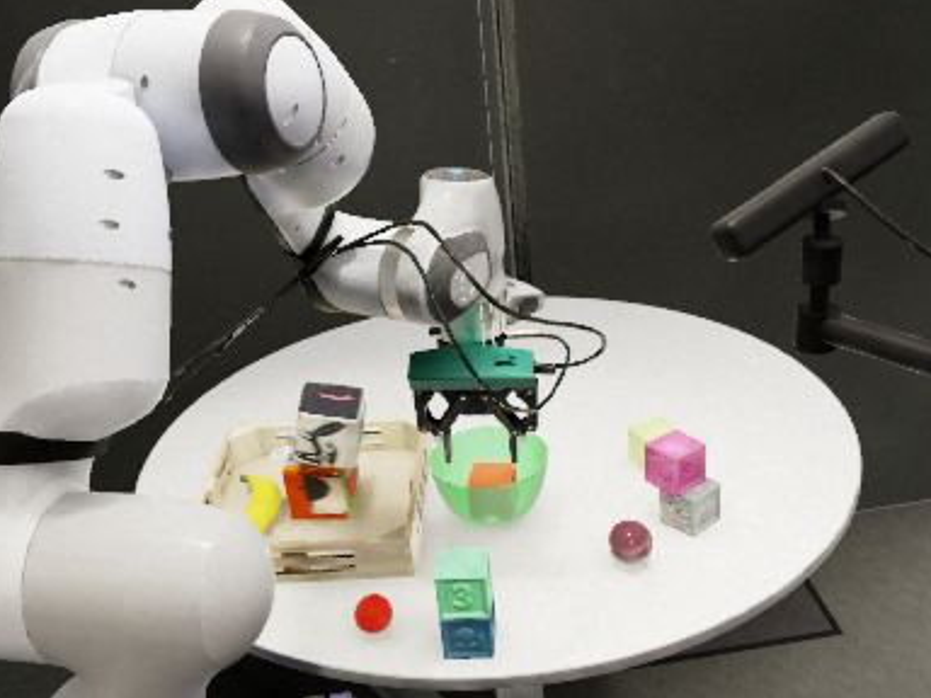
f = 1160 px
How far should the jaws open to grab the pink cube located at [675, 449], in m? Return JSON.
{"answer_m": 0.07}
Work out how far the green cube located at [469, 565] is from the multicoloured patterned block located at [304, 502]. [m] Return JSON.
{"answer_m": 0.34}
Looking at this photo, what's the depth of the multicoloured patterned block located at [304, 502], in m? Return JSON.
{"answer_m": 1.47}
Estimate how far from the lens the grey block located at [692, 519] is. [m] Return JSON.
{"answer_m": 1.40}
